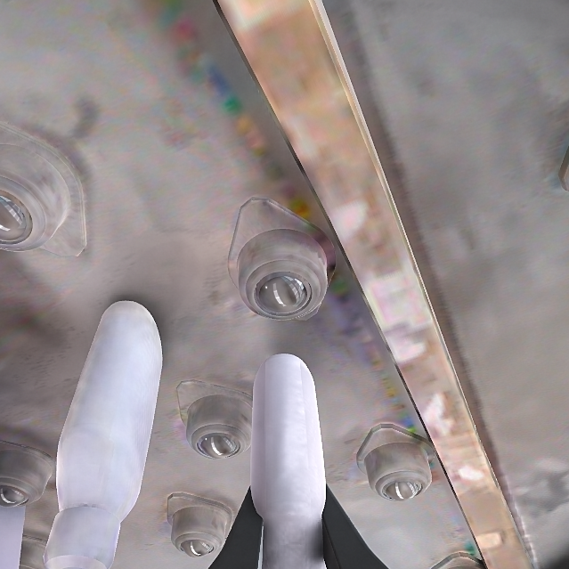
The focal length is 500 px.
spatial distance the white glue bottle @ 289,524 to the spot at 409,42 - 11.0 centimetres
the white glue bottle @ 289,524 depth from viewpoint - 11.0 centimetres
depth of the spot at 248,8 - 9.1 centimetres
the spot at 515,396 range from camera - 19.0 centimetres
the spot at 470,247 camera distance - 14.6 centimetres
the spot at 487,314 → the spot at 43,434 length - 17.4 centimetres
